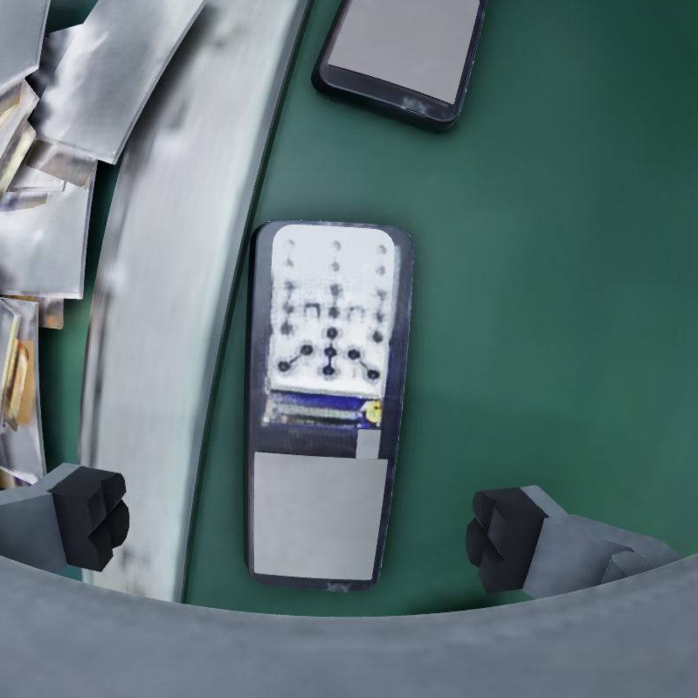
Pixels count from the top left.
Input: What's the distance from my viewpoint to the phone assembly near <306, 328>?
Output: around 4.9 in
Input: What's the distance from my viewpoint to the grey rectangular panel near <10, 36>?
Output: around 3.4 in
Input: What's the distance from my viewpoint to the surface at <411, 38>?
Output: around 4.5 in
